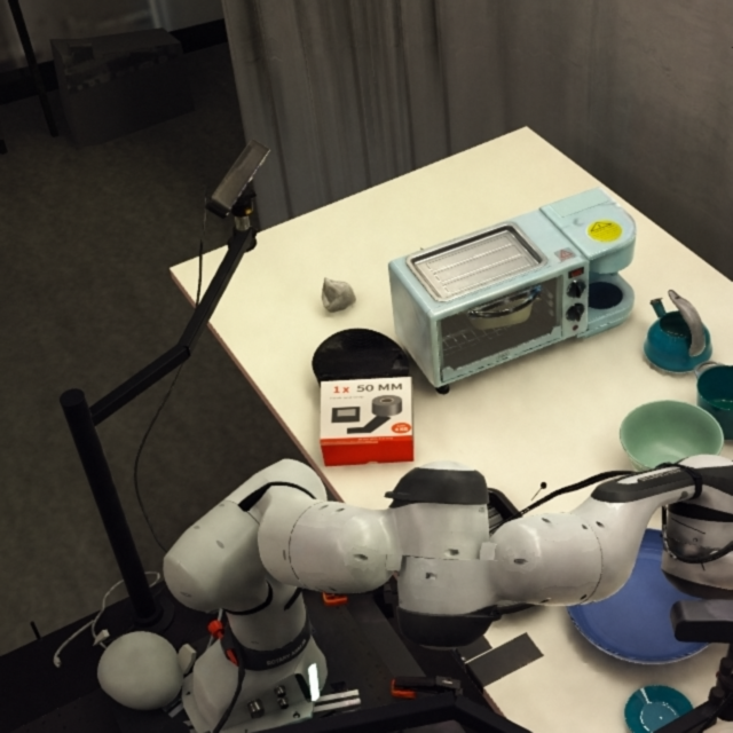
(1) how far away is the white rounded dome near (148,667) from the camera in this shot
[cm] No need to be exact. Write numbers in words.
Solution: one hundred eighty-eight centimetres
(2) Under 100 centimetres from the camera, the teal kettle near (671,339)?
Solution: no
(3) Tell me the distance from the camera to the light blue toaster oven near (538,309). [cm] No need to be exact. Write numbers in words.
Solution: two hundred twenty-seven centimetres
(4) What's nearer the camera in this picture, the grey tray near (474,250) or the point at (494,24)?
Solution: the grey tray near (474,250)
